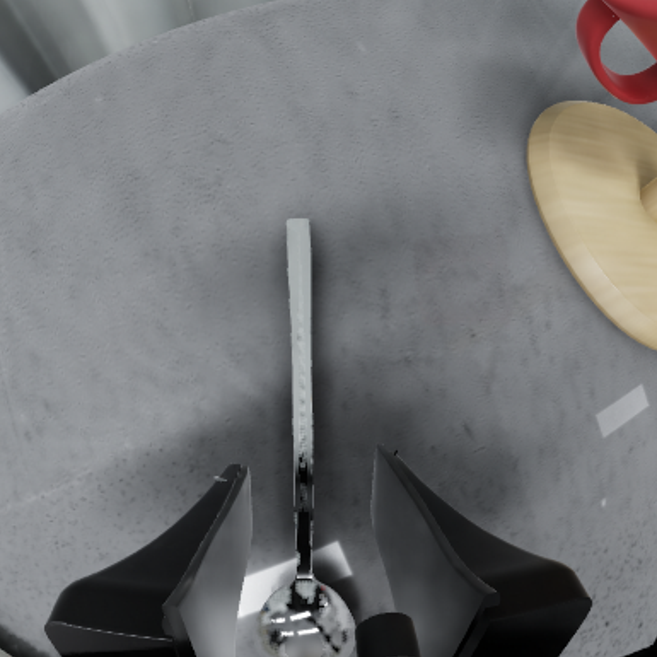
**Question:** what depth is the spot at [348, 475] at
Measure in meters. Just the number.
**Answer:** 0.146

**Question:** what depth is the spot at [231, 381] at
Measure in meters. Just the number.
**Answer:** 0.152

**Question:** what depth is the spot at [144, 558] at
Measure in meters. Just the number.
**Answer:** 0.059

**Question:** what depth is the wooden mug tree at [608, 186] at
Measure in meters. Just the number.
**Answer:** 0.177

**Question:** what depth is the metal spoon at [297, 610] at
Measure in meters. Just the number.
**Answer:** 0.116

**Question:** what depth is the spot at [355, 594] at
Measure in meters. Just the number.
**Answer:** 0.135

